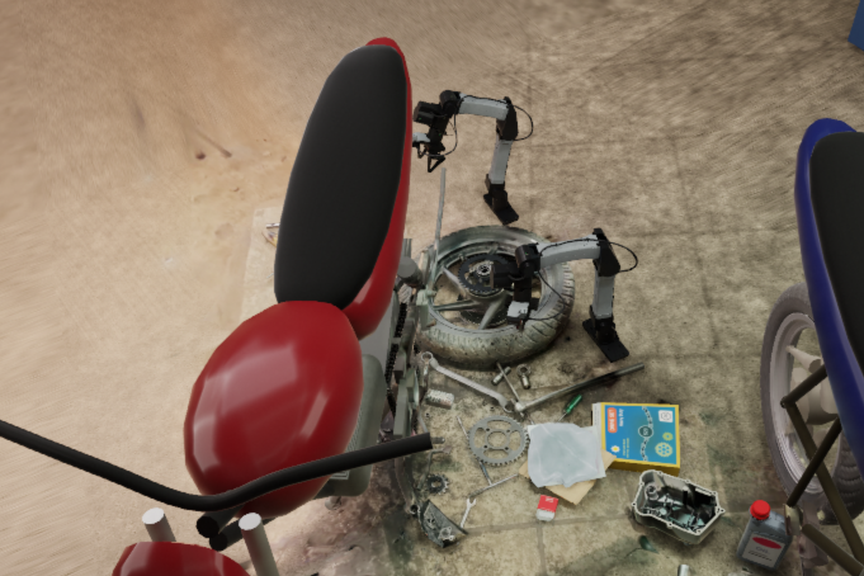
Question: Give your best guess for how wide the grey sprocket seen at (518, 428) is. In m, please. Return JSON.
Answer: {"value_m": 0.18}

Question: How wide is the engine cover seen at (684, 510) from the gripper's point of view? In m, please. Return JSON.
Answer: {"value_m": 0.23}

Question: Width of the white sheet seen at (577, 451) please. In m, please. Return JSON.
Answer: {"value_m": 0.21}

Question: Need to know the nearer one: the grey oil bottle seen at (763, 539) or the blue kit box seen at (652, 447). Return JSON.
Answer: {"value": "grey oil bottle"}

